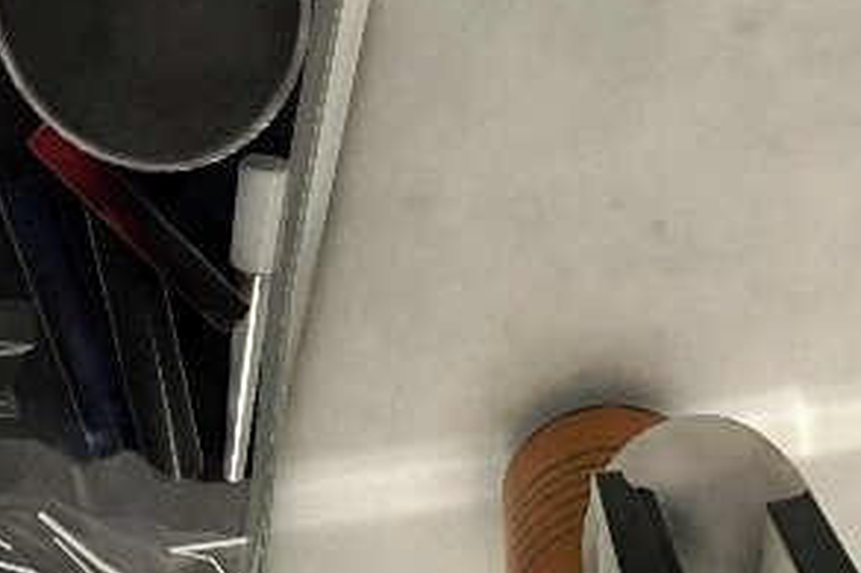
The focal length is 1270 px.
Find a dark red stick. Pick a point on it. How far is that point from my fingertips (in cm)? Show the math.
Where the fingertips would meet: at (691, 537), depth ≈ 17.1 cm
Dark red stick: at (95, 174), depth ≈ 22.4 cm
Forward = object depth − fingertip depth = 22.4 − 17.1 = 5.3 cm
Right of the fingertips ≈ -9.6 cm
Down from the fingertips ≈ -5.6 cm
Straight-line distance = √(forward² + right² + down²) = √(5.3² + (-9.6)² + (-5.6)²) = 12.3 cm
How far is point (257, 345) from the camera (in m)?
0.25
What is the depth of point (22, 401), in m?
0.26
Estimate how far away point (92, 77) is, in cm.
21.7
